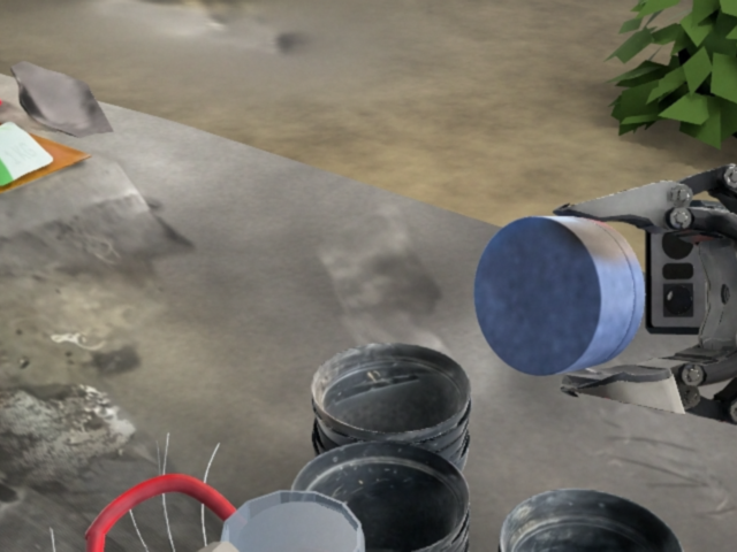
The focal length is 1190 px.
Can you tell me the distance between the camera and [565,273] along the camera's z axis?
1.525ft

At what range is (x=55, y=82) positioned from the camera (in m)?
2.228

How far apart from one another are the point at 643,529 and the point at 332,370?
1.062 feet

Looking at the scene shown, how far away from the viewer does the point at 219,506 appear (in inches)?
20.96

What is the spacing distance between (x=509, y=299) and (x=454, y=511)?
0.540 metres

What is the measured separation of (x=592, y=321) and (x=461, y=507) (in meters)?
0.552

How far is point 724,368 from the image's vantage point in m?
0.479

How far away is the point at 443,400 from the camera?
45.04 inches

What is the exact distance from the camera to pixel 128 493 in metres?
0.530

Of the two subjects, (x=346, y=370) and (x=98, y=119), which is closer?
(x=346, y=370)

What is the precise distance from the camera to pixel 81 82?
2236 millimetres

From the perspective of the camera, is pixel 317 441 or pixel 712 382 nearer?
pixel 712 382

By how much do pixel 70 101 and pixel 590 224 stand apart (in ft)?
6.160

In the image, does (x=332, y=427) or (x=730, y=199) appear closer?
(x=730, y=199)

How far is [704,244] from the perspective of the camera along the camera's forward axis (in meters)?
0.512

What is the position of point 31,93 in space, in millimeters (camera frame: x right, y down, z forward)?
(-620, -336, 2188)

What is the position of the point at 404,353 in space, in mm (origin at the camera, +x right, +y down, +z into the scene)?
(35, 76, 1162)
